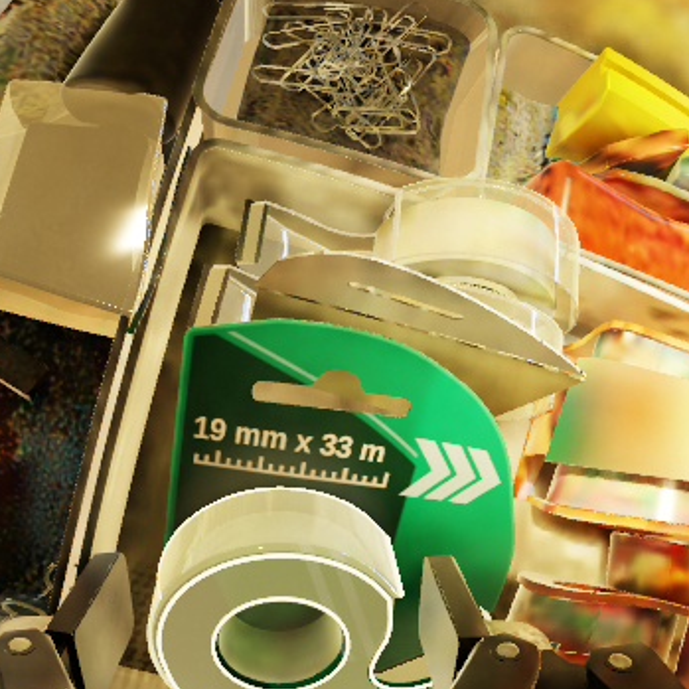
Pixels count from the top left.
I need the actual distance from the clear plastic packaging at pixel (668,399) to the spot at pixel (149,666), not the on-screen one. Report lengths in millimeters.
Answer:
The direct distance between the clear plastic packaging at pixel (668,399) and the spot at pixel (149,666) works out to 171 mm.
Determine whether the clear plastic packaging at pixel (668,399) is located at a distance greater than 70 mm from the camera. Answer yes or no.
Answer:
Yes.
Going by depth from the camera, is the spot at pixel (149,666) the nearer one relative to the green packet at pixel (293,484)? Answer yes or no.
Answer:
No.
I need to know which of the spot at pixel (174,532) and the spot at pixel (607,688) is farther from the camera.
Answer:
Of the spot at pixel (174,532) and the spot at pixel (607,688), the one with the larger depth is the spot at pixel (174,532).
How far away from the viewer does the spot at pixel (299,310) sit in millimeters?
Answer:
Judging by eye, the spot at pixel (299,310) is 135 mm from the camera.
How far back from the lens is the spot at pixel (8,74) in millimeters?
Answer:
Measured from the camera, the spot at pixel (8,74) is 147 mm away.
